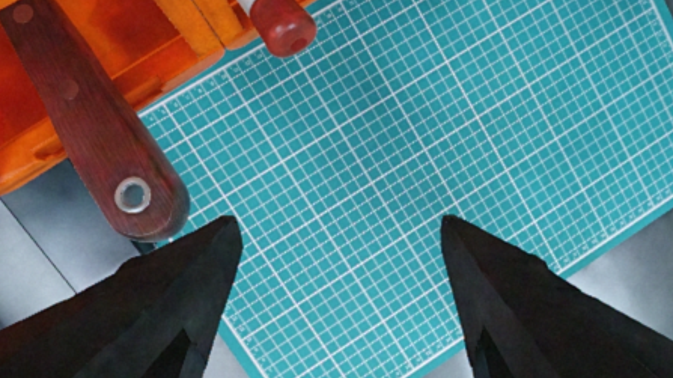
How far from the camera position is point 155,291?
72 mm

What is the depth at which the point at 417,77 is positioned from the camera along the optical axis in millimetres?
331

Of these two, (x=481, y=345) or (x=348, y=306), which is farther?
(x=348, y=306)

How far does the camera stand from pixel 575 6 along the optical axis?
0.337m

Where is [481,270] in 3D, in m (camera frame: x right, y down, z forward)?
(0.027, 0.015, 0.078)

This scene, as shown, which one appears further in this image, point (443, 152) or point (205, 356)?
point (443, 152)

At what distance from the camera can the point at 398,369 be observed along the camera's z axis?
13.70 inches

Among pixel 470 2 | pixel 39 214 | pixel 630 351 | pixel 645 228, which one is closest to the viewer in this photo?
pixel 630 351

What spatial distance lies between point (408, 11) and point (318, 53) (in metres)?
0.077

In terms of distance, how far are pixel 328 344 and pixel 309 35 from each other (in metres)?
0.260

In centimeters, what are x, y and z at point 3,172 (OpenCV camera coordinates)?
(-11.9, -0.6, 16.4)

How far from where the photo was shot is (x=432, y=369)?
0.351 meters

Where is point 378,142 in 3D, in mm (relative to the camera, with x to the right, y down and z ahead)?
(34, -37, 332)

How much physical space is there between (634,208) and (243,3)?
1.191ft

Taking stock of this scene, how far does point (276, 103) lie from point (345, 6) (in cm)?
8.9

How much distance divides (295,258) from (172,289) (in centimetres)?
26.2

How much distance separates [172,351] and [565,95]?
1.168 ft

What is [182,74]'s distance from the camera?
0.554 ft

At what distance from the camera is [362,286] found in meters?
0.340

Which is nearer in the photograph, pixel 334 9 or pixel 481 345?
pixel 481 345

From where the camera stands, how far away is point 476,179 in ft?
1.119

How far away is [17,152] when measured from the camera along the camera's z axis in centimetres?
16.3

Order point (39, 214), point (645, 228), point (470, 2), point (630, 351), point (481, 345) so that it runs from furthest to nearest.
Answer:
point (645, 228) → point (470, 2) → point (39, 214) → point (481, 345) → point (630, 351)
